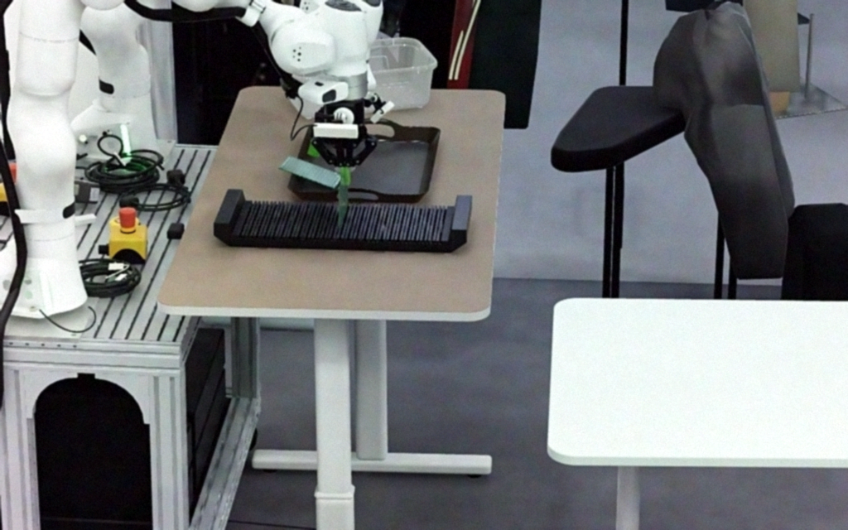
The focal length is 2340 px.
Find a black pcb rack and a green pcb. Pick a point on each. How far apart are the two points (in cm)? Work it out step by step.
Black pcb rack: at (272, 220), depth ~ 449.2 cm
Green pcb: at (298, 164), depth ~ 475.0 cm
Gap across the image ~ 12.5 cm
Depth gap = 475.0 - 449.2 = 25.8 cm
Distance = sqrt(gap across the image**2 + depth gap**2) = sqrt(12.5**2 + 25.8**2) = 28.7 cm
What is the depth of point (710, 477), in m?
5.450
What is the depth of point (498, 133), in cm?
500.7
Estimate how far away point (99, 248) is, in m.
4.704
